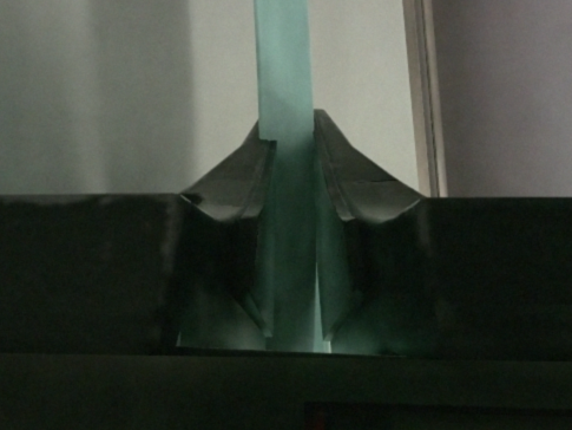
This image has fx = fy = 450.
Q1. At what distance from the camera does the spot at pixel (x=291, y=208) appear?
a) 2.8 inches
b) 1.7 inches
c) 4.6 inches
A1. c

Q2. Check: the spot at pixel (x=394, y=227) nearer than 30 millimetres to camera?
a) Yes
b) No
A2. b

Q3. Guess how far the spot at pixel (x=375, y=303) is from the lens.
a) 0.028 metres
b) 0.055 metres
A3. b

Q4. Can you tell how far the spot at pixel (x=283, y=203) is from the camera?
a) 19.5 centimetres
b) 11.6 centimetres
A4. b

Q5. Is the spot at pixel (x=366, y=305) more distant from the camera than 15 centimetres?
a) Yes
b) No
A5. b

